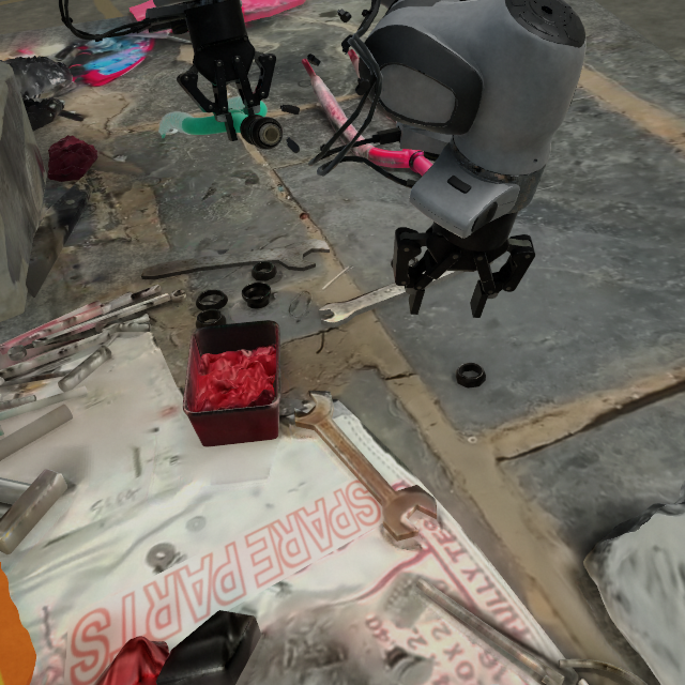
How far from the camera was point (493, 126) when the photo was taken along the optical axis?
722 mm

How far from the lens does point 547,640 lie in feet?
2.383

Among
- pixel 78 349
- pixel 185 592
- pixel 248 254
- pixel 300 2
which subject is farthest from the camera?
pixel 300 2

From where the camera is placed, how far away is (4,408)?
1006 millimetres

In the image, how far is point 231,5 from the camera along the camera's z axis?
1.118m

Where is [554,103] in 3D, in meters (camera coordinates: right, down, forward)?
(0.170, -0.192, 0.701)

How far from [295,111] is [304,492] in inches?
14.55

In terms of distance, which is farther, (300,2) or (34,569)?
(300,2)

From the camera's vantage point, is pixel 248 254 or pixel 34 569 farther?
pixel 248 254

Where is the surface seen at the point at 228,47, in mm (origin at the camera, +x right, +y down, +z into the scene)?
(-150, -388, 1152)

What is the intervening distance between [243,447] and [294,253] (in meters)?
0.371

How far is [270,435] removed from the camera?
0.930m

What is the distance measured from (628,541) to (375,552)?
22.5cm

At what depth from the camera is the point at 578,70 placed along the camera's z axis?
694 mm

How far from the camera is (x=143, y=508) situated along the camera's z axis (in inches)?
34.48

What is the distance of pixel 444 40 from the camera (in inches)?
27.44

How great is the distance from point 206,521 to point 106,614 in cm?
12.7

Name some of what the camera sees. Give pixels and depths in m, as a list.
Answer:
- long silver wrench (373, 301): 1.109 m
- black angular block (229, 635): 0.724 m
- teal bicycle fork (209, 122): 1.216 m
- rusty brown wrench (396, 508): 0.839 m
